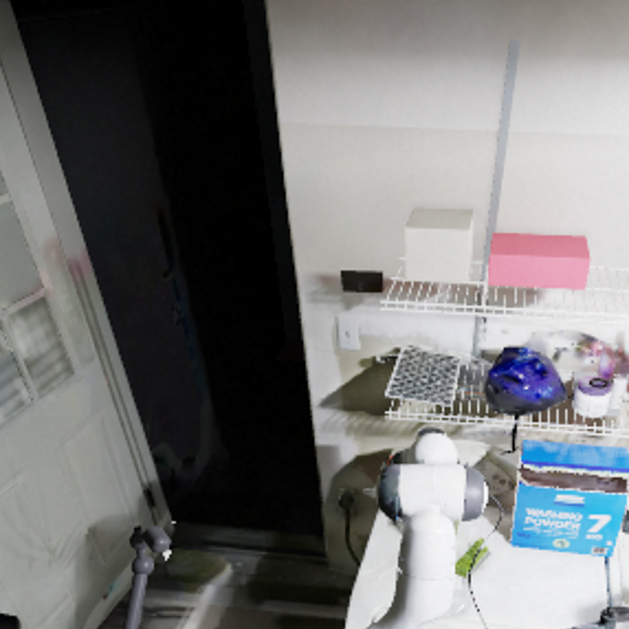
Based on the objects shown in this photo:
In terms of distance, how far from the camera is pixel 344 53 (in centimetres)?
178.3

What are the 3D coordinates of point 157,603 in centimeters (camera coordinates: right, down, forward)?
(-69.0, 128.4, 270.9)

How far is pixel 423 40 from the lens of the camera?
1.713m

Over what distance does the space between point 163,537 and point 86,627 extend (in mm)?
1726

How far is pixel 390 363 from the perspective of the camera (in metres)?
2.123

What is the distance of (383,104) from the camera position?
1.801 metres

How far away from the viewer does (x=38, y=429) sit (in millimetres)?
2184

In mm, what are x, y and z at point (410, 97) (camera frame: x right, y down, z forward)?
(264, -532, 1775)

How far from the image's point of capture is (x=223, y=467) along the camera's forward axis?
3.362 metres

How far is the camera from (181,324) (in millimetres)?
3139

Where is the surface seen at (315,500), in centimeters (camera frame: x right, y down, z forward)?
(0.9, 93.5, 305.4)

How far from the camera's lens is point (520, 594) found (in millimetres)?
1514

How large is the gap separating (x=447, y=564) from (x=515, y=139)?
1155 mm

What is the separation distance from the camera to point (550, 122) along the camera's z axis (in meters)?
1.690
